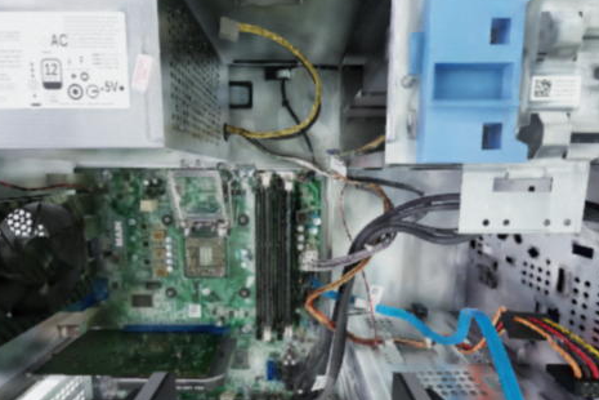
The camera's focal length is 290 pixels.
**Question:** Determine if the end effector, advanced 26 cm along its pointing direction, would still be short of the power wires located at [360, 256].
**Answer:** No.

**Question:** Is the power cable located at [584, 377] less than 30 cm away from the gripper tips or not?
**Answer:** Yes.

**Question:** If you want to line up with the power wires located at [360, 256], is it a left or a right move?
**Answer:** Right, judging by the image.

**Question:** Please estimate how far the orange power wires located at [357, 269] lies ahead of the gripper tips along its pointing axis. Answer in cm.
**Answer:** Around 12.7 cm forward.

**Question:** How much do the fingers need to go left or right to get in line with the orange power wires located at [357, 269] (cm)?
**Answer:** 5.7 cm to the right, approximately.

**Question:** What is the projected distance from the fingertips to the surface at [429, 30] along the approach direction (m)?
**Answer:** I'd say 0.025 m.

